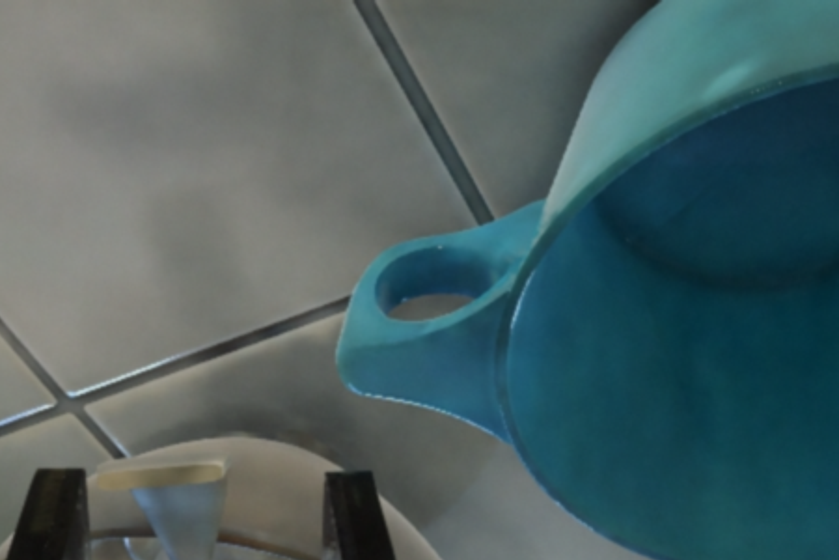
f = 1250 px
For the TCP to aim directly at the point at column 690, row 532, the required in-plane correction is 8.2 centimeters right and 1.7 centimeters down.
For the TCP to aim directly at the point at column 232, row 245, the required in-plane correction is 0.3 centimeters right and 1.3 centimeters up.
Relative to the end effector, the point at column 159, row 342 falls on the left.
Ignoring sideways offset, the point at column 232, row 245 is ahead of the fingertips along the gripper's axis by 9.3 centimeters.
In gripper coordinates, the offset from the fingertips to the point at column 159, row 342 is 1.3 centimeters left, 1.4 centimeters down and 10.5 centimeters forward.
